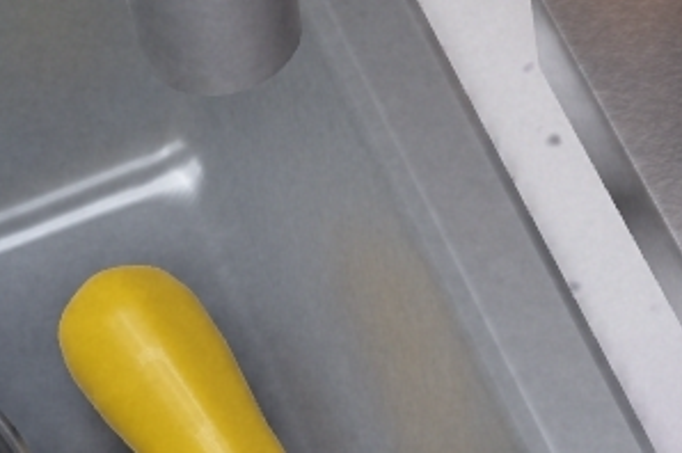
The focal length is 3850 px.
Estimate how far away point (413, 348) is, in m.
0.54
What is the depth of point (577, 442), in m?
0.50
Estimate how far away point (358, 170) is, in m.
0.55
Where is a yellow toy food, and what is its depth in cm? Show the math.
Location: (120, 326)
Edge pixels: (105, 420), (223, 341)
Size in the image = √((223 − 105)² + (420 − 341)²) = 142 px
Real size ≈ 2.1 cm
Depth = focal length × real size / size in the image = 3850 × 2.1 / 142 = 56.9 cm
